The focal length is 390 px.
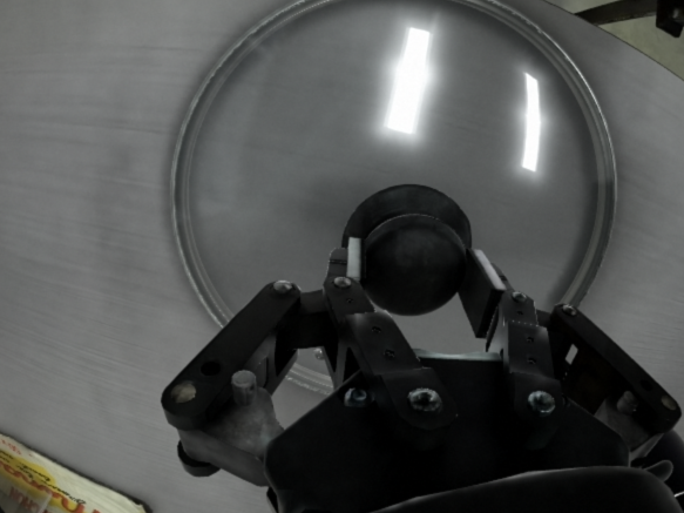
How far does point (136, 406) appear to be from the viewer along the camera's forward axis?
287 mm

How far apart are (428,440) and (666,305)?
0.28 meters

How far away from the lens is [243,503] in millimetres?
350

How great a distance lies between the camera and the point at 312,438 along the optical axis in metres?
0.07

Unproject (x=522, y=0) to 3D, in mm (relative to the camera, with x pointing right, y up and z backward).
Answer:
(89, 126, -148)

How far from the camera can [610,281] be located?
0.21 m

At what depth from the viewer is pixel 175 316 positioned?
239mm

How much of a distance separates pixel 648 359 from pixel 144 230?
0.39 m

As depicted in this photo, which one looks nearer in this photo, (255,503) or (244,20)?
(244,20)

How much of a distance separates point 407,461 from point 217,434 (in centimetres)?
3.9

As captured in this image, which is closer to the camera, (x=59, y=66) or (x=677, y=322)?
(x=59, y=66)

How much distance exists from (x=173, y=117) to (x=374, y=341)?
163mm

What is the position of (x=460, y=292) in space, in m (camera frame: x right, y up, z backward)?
(0.051, -0.016, -0.162)

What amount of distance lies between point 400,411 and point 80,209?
0.762 ft

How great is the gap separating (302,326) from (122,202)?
0.16 meters

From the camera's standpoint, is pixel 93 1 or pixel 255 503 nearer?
pixel 93 1

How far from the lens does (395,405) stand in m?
0.07

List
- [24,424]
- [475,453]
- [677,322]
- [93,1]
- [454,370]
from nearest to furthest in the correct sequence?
[475,453], [454,370], [93,1], [677,322], [24,424]

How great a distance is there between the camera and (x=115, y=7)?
0.505ft

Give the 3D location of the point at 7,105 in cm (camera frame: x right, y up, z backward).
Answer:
(-21.8, 10.1, -17.5)

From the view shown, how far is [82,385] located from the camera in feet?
0.93

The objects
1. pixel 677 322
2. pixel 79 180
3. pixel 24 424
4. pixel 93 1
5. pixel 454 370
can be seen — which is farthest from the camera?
pixel 24 424

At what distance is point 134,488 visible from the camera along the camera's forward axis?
364 mm
